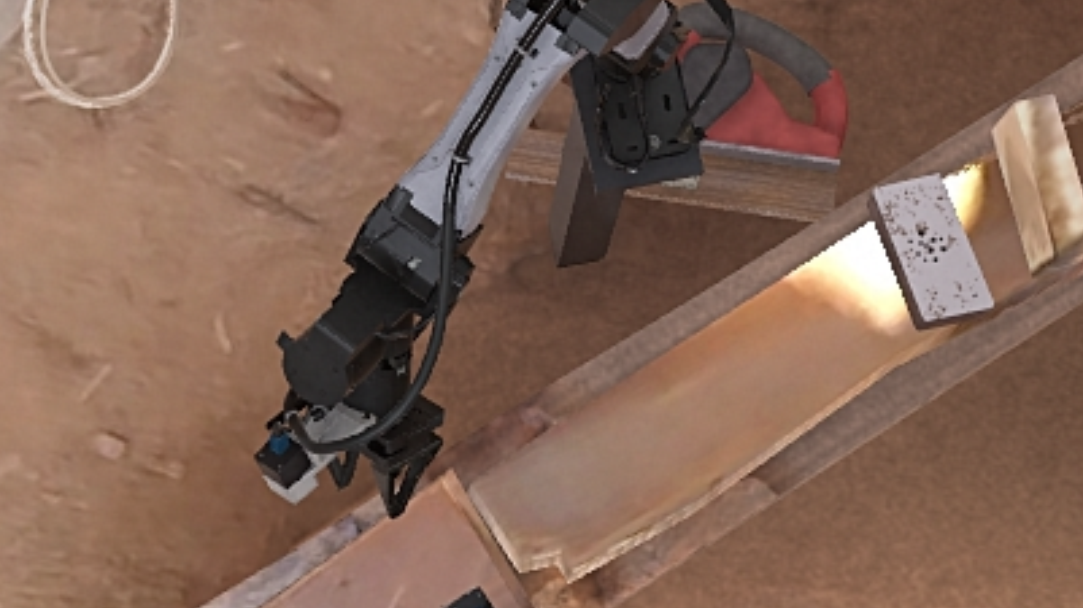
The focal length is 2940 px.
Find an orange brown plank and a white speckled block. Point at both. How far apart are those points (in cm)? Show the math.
Orange brown plank: pixel (595, 468), depth ≈ 245.1 cm
White speckled block: pixel (946, 285), depth ≈ 245.8 cm
Offset across the image ≈ 33.1 cm
Depth offset = 245.8 − 245.1 = 0.7 cm
Straight-line distance = √(offset across the image² + depth offset²) = √(33.1² + 0.7²) = 33.1 cm
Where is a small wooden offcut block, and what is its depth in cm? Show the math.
Location: (1073, 236)
Edges: (1019, 100), (1068, 270)
Size in pixels = √((1068 − 1019)² + (270 − 100)²) = 177 px
Real size ≈ 15.4 cm
Depth = focal length × real size ÷ size in pixels = 2940 × 15.4 ÷ 177 = 255.8 cm
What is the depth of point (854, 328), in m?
2.48
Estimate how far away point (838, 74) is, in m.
3.06
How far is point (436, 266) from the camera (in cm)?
218.3
